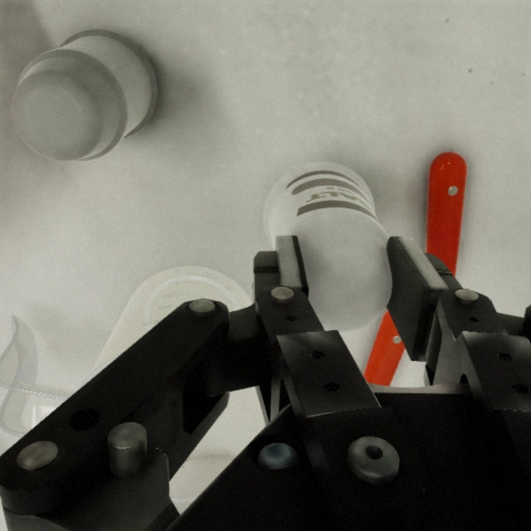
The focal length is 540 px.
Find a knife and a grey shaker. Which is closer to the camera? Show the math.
Knife: at (440, 189), depth ≈ 25.0 cm
Grey shaker: at (77, 90), depth ≈ 16.9 cm
Comparison: 16.9 < 25.0
Closer: grey shaker
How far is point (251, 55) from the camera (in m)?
0.232
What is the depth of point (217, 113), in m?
0.242
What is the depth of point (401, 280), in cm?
15.3
